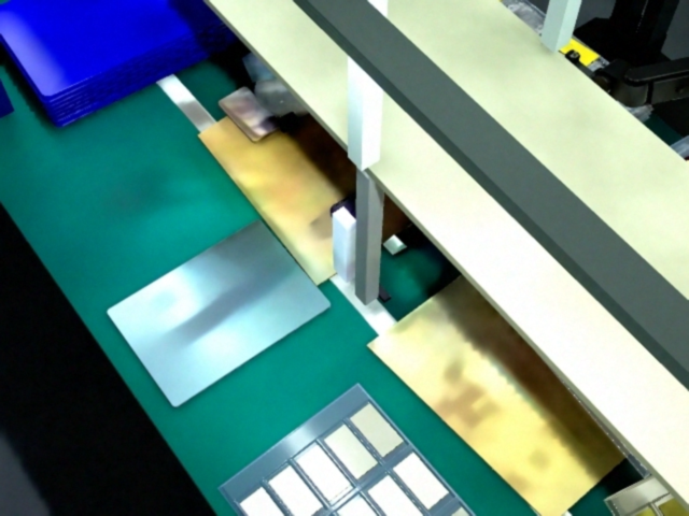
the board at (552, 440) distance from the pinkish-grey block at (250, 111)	1.05 metres
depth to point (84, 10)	2.39 metres
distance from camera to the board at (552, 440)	1.92 metres
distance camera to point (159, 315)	2.06 metres
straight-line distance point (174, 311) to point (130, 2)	0.84 metres
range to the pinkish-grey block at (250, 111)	2.34 metres
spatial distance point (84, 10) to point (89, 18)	0.03 metres
